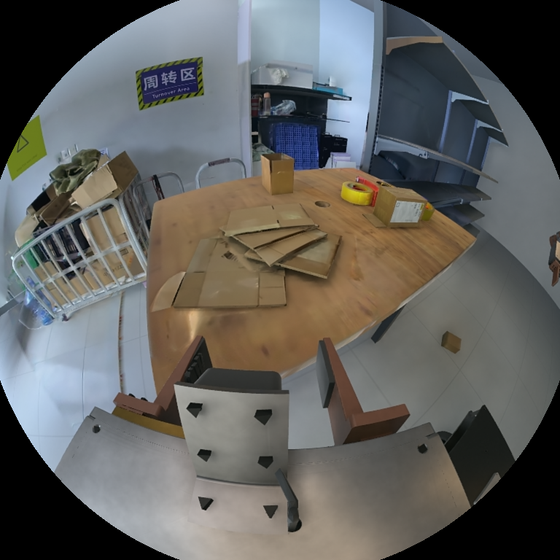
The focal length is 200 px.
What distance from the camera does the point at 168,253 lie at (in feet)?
1.43

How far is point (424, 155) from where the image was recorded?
64.5 centimetres

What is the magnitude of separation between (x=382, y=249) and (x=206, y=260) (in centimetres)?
40.2

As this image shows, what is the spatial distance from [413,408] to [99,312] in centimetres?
229.3

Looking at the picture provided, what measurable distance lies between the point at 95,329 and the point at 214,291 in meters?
1.54

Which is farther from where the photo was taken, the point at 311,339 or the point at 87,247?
the point at 87,247

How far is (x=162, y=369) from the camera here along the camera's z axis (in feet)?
0.80

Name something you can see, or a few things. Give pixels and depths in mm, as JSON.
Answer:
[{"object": "small brown box", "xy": [279, 181], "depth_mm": 629}, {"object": "flat carton", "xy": [273, 257], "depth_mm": 369}, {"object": "yellow tape roll", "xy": [354, 195], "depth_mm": 605}, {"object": "brown cardboard box", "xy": [394, 203], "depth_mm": 470}]

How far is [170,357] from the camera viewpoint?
26.0cm

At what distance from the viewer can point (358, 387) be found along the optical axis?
36.51 inches

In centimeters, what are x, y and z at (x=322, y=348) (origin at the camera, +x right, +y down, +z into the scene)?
(2.5, 4.1, 11.5)

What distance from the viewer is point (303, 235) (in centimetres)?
43.4

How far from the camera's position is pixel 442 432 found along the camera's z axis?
56.6cm

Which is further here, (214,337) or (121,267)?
(121,267)

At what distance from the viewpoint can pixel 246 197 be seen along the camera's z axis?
64.5cm

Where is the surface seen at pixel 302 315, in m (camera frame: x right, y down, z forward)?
(0.036, 0.056, 0.320)

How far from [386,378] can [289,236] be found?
100.9cm

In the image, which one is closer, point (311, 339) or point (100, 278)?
point (311, 339)
